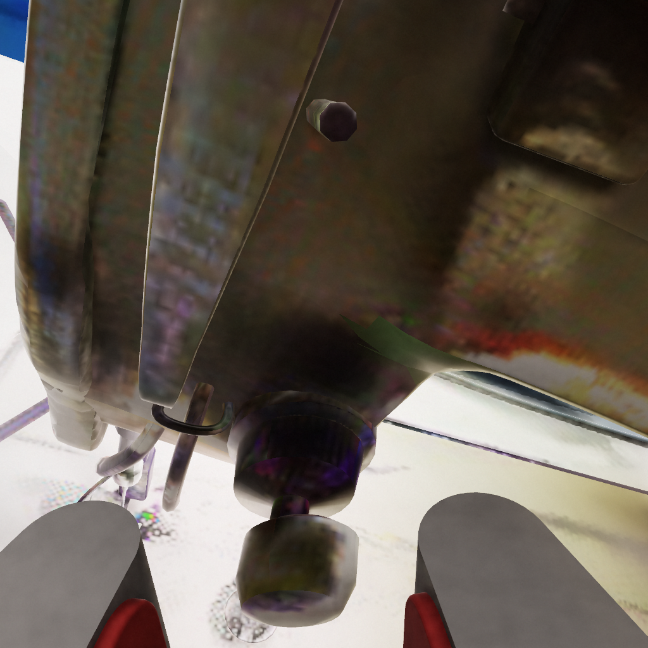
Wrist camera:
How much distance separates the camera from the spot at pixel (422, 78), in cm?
8.2 centimetres.

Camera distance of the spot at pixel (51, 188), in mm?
Looks like 95 millimetres.

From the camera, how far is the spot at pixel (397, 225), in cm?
It's about 9.2 centimetres away.

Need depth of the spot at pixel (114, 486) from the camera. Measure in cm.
The camera is 23.3 centimetres from the spot at pixel (114, 486).

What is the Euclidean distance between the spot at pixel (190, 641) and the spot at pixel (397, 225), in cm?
The distance is about 17.8 centimetres.

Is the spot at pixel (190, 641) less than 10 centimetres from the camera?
nope

